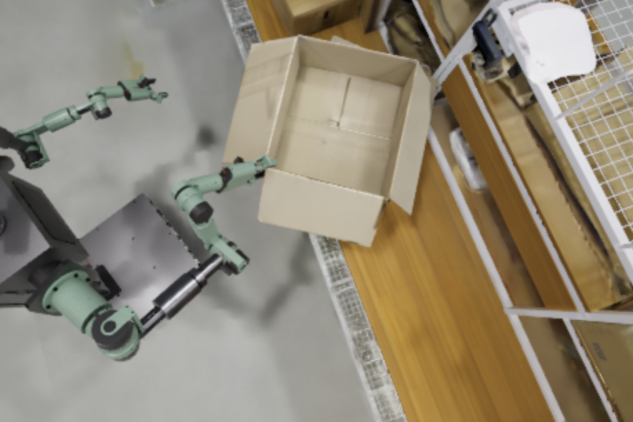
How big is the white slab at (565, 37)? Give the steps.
True span ≈ 19.6 cm
Edge pixels: (522, 48), (589, 31)
Apparent span = √((589 − 522)² + (48 − 31)²) = 69 px
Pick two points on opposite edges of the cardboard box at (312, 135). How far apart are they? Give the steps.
True span ≈ 63.7 cm
Edge pixels: (231, 118), (421, 159)
Apparent span = √((421 − 231)² + (159 − 118)²) = 194 px
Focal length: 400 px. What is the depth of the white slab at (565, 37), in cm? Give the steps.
Depth = focal length × true span ÷ apparent span = 400 × 19.6 ÷ 69 = 113.6 cm
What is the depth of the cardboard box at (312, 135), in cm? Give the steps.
Depth = focal length × true span ÷ apparent span = 400 × 63.7 ÷ 194 = 131.3 cm
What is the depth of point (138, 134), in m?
2.564
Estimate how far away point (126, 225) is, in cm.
207.8
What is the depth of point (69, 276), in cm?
104.1
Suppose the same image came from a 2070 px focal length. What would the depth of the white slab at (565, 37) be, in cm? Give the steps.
Depth = focal length × true span ÷ apparent span = 2070 × 19.6 ÷ 69 = 588.0 cm
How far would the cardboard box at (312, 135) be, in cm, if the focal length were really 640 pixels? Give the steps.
Depth = focal length × true span ÷ apparent span = 640 × 63.7 ÷ 194 = 210.1 cm
